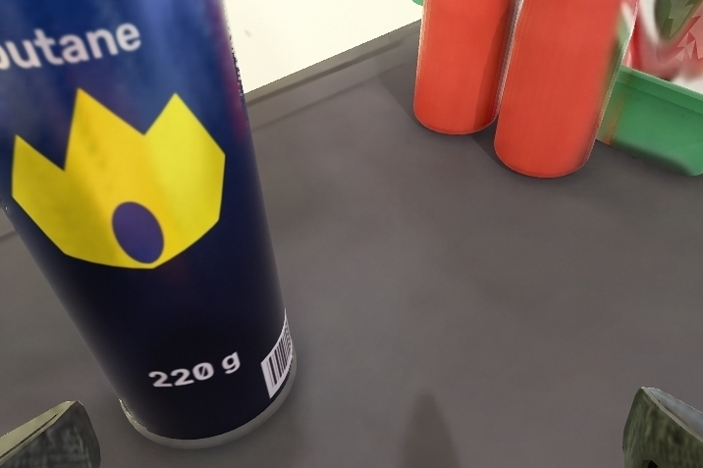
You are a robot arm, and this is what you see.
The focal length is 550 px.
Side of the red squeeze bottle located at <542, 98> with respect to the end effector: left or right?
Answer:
Pretty sure it's right.
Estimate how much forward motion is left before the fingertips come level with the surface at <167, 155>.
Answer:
Approx. 4.8 cm.
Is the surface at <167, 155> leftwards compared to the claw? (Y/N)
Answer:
Y
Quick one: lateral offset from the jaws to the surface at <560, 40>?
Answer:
My estimate is 9.3 cm right.
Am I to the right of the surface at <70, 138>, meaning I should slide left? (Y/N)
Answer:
Y
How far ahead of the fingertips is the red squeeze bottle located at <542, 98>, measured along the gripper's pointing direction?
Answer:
21.0 cm more.
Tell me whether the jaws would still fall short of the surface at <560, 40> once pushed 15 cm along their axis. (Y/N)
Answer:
Y
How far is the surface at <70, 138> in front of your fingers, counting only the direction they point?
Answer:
That'd be 4.0 cm.
